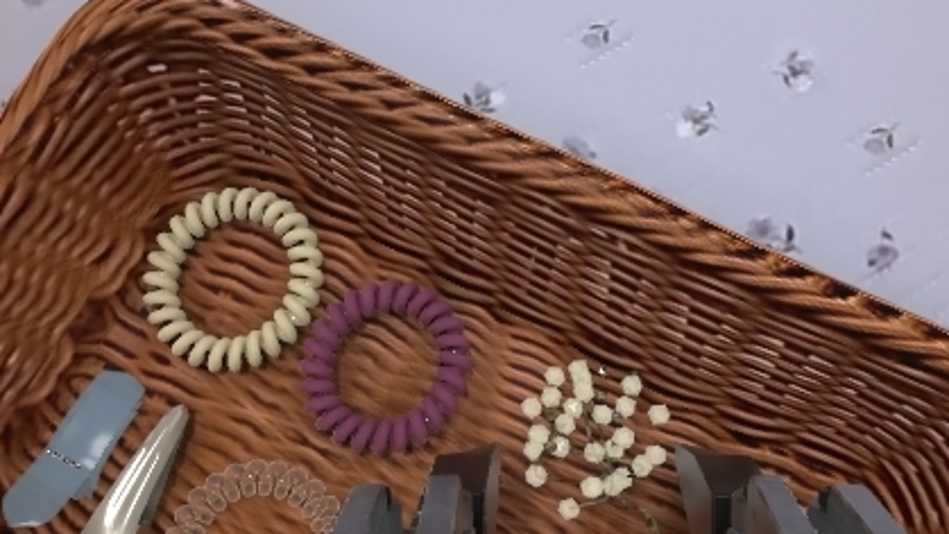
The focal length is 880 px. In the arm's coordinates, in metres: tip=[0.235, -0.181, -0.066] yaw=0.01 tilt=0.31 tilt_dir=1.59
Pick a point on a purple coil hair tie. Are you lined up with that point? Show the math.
Purple coil hair tie: pixel (361, 433)
Spot straight below the gripper: (584, 452)
Offset right in the image: about -0.062 m
Offset up in the image: about 0.005 m
Image right, in the arm's axes = (cos(yaw), sin(yaw)) = (cos(0.01), sin(0.01)) = (1.000, 0.010)
Image up, in the arm's axes = (-sin(yaw), cos(yaw)) = (-0.010, 1.000)
Move = offset right * image right + offset up * image up = -0.062 * (1.000, 0.010) + 0.005 * (-0.010, 1.000) = (-0.062, 0.004) m
New position = tip + move = (0.235, -0.181) + (-0.062, 0.004) = (0.173, -0.177) m
Distance to move = sqrt((-0.062)^2 + 0.004^2) = 0.062 m
Lined up (within 0.02 m)? 0.062 >= 0.02, so no
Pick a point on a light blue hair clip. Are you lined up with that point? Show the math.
Light blue hair clip: pixel (87, 453)
Spot straight below the gripper: (584, 452)
Offset right in the image: about -0.140 m
Offset up in the image: about -0.002 m
Image right, in the arm's axes = (cos(yaw), sin(yaw)) = (cos(0.01), sin(0.01)) = (1.000, 0.010)
Image up, in the arm's axes = (-sin(yaw), cos(yaw)) = (-0.010, 1.000)
Move = offset right * image right + offset up * image up = -0.140 * (1.000, 0.010) + (-0.002) * (-0.010, 1.000) = (-0.140, -0.003) m
New position = tip + move = (0.235, -0.181) + (-0.140, -0.003) = (0.095, -0.184) m
Distance to move = sqrt((-0.140)^2 + (-0.003)^2) = 0.140 m
Lined up (within 0.02 m)? 0.140 >= 0.02, so no
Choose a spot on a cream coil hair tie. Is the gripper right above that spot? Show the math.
Cream coil hair tie: pixel (268, 331)
Spot straight below the gripper: (584, 452)
Offset right in the image: about -0.091 m
Offset up in the image: about 0.034 m
Image right, in the arm's axes = (cos(yaw), sin(yaw)) = (cos(0.01), sin(0.01)) = (1.000, 0.010)
Image up, in the arm's axes = (-sin(yaw), cos(yaw)) = (-0.010, 1.000)
Move = offset right * image right + offset up * image up = -0.091 * (1.000, 0.010) + 0.034 * (-0.010, 1.000) = (-0.091, 0.033) m
New position = tip + move = (0.235, -0.181) + (-0.091, 0.033) = (0.144, -0.148) m
Distance to move = sqrt((-0.091)^2 + 0.033^2) = 0.097 m
Lined up (within 0.02 m)? 0.097 >= 0.02, so no
